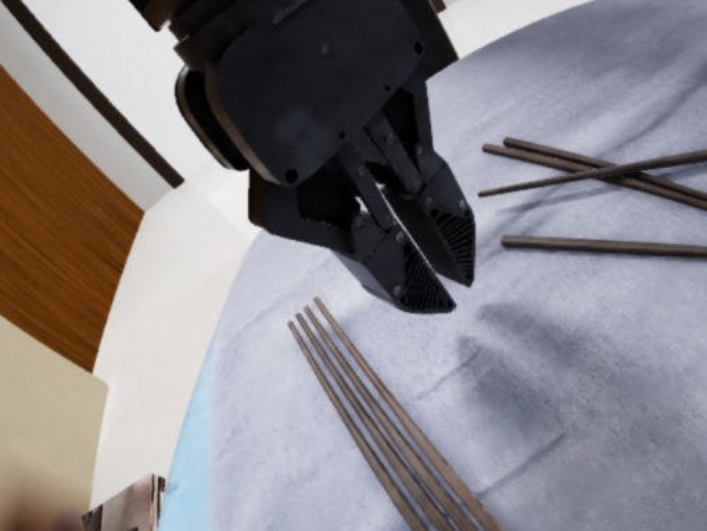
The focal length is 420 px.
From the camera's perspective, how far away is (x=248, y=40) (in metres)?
0.10

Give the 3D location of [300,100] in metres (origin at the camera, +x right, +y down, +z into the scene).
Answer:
(-0.016, -0.048, 0.118)

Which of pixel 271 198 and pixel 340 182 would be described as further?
pixel 340 182

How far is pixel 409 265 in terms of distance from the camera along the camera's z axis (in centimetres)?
18.9

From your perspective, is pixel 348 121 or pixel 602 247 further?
pixel 602 247

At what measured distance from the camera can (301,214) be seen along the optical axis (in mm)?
158

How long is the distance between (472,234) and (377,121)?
8.8 centimetres

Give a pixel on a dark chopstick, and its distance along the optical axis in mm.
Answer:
(675, 160), 201 mm

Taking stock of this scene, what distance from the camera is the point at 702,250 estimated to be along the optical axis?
17.0 centimetres

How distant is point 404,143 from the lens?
0.573ft

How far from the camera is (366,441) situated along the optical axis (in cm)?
22.3

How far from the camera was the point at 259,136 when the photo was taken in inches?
4.48

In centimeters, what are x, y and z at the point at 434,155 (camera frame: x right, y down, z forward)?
(3.5, -4.7, 17.8)

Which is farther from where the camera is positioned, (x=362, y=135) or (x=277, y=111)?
(x=362, y=135)

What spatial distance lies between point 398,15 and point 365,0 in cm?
1.5

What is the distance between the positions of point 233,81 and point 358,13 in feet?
0.16

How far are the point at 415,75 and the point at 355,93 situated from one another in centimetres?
5.0

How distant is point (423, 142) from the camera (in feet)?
0.58
